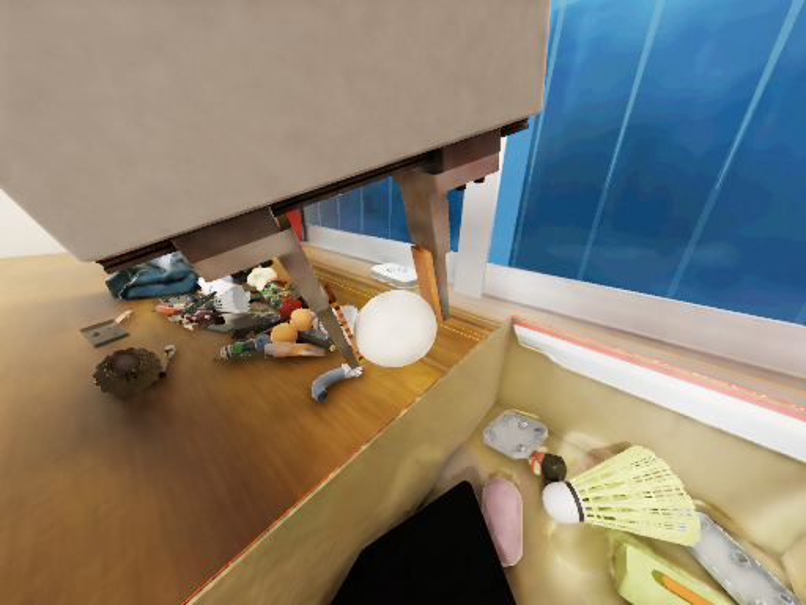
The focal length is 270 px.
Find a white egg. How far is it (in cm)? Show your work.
Location: (392, 315)
Opposite edges: (352, 328), (436, 328)
Size in pixels = 436 − 352 = 84 px
Actual size ≈ 3.8 cm
Distance = focal length × actual size / size in pixels = 270 × 3.8 / 84 = 12.2 cm
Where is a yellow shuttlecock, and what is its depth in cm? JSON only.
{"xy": [564, 493], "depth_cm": 20.1}
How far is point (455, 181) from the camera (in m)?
0.09
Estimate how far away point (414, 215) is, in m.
0.11
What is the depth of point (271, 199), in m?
0.07
